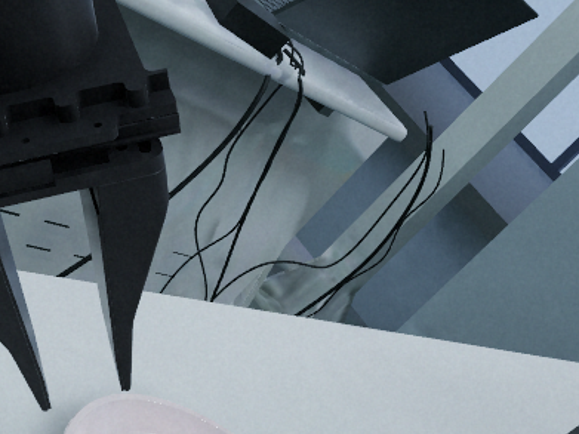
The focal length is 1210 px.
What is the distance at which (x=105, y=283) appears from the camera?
355mm

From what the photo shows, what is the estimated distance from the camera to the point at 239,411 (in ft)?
1.987

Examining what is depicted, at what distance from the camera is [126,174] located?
33.5cm

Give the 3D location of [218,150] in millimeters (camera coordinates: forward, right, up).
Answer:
(1264, -75, 69)

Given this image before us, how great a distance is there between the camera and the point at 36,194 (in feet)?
1.083

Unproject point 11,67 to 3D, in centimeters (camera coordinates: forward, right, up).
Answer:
(33.1, -7.7, 4.1)

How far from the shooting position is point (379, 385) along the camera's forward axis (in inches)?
31.18

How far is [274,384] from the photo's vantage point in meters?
0.665

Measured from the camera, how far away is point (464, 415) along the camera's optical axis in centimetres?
87.8

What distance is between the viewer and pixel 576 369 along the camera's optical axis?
1.291m
